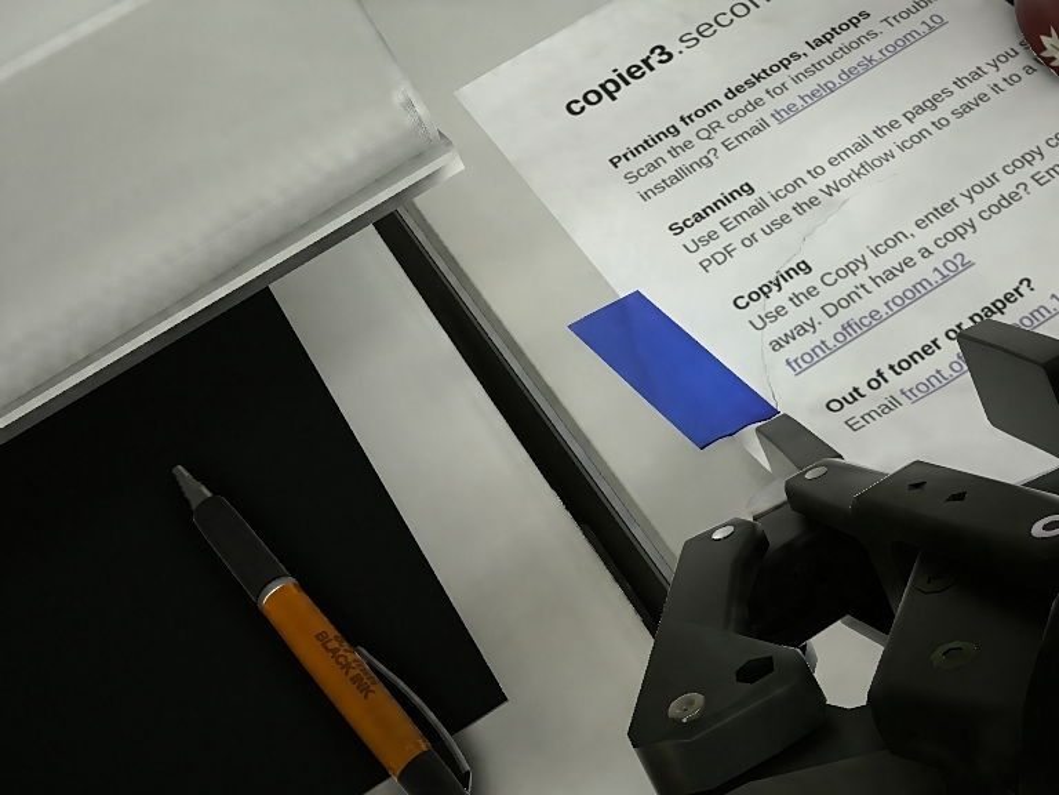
<question>How wide must the gripper open to fit around the orange pen at [258, 574]?</question>
<answer>approx. 1.2 cm</answer>
<question>In this picture, how far from the camera is the orange pen at [258, 574]?</question>
<answer>approx. 31.5 cm</answer>
